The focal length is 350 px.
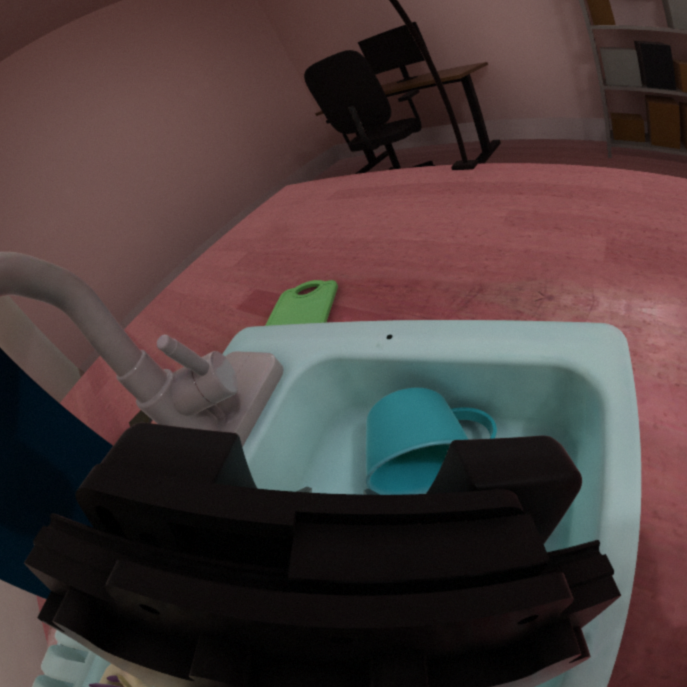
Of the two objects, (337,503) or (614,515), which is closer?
(337,503)

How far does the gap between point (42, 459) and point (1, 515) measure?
0.035 meters

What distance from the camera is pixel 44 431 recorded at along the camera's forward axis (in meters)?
0.108

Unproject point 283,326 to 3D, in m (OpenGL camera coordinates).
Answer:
(-0.043, 0.012, -0.250)

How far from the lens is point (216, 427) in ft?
0.615

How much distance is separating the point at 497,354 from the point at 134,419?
0.477m

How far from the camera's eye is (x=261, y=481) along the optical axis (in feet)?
0.604

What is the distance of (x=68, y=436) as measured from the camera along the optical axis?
0.386 feet

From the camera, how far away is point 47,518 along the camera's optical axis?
0.337 ft

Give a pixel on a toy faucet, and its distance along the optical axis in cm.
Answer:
(252,376), 20.8 cm

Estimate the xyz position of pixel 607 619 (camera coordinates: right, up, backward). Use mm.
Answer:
(87, -89, -66)

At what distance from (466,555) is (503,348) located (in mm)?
146

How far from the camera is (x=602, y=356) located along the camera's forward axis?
13.2 cm

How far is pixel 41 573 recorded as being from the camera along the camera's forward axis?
27 millimetres

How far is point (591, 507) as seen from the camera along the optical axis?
106 millimetres

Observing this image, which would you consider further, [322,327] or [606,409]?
[322,327]

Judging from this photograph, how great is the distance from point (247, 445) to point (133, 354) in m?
0.079
